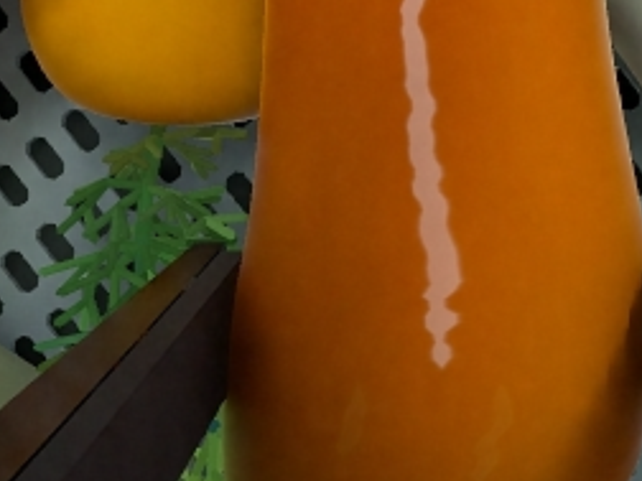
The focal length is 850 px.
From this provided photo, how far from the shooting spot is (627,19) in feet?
0.34

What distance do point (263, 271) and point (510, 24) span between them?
3.3 centimetres

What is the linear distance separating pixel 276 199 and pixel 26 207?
0.248 feet

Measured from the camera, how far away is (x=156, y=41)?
10.0 centimetres

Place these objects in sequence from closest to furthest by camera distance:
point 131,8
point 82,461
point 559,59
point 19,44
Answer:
point 82,461 < point 559,59 < point 131,8 < point 19,44

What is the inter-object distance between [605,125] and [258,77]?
0.04m

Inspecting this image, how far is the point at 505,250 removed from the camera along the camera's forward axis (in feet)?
0.25

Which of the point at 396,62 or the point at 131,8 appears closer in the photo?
the point at 396,62

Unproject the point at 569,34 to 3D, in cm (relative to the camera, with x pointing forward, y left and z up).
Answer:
(7.8, -2.3, 1.9)

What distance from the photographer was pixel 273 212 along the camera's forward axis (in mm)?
83

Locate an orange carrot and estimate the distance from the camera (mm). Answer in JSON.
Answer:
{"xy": [459, 24], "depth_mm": 74}

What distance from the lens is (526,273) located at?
2.97 inches

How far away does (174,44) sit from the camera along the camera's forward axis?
10.1 cm

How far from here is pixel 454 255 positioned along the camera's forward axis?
0.245 ft

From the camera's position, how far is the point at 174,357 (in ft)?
0.24

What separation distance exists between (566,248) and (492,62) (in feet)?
0.06

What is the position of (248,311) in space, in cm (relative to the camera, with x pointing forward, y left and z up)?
(8.6, 0.7, -0.7)
